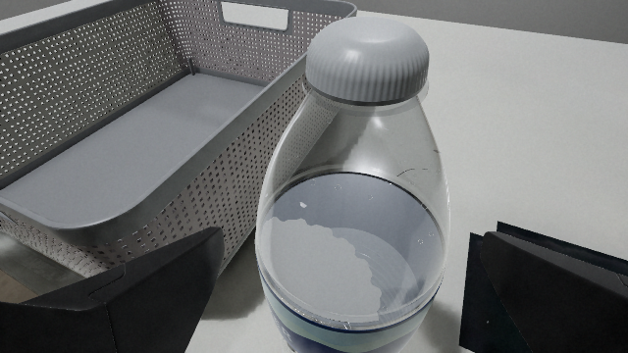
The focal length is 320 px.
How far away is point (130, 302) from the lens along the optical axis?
62 mm

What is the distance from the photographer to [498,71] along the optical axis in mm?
503

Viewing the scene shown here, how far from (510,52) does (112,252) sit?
0.648 m

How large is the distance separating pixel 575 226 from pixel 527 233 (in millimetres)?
47

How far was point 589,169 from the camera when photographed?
0.335m

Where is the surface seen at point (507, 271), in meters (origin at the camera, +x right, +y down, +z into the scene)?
(0.056, 0.027, 0.091)

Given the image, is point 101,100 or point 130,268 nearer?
point 130,268

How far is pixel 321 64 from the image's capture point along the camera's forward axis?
62mm

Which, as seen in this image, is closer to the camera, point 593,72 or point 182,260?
point 182,260

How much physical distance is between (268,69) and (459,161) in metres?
0.282

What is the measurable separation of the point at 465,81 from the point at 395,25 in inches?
18.84

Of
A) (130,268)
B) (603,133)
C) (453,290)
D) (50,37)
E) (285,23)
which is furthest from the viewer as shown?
(285,23)

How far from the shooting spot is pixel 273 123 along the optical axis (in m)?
0.243

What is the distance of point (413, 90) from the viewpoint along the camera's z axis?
63 millimetres

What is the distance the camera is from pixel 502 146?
364 mm

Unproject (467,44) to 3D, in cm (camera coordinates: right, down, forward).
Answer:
(28.2, -24.2, 58.3)

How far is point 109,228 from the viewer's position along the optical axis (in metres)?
0.137

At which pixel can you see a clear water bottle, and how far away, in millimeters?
[350,273], 77 millimeters
